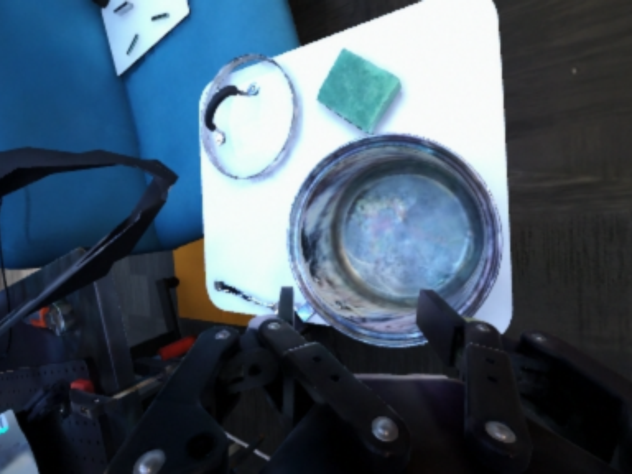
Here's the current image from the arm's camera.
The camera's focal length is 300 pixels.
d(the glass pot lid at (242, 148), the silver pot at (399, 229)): 9.1 in
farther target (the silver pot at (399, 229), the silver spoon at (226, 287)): The silver spoon
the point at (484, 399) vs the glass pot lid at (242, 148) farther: The glass pot lid at (242, 148)
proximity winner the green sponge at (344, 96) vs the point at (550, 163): The green sponge at (344, 96)
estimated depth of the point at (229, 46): 25.2 in
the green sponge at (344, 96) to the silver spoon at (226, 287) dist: 12.6 in
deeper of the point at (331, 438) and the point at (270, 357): The point at (270, 357)
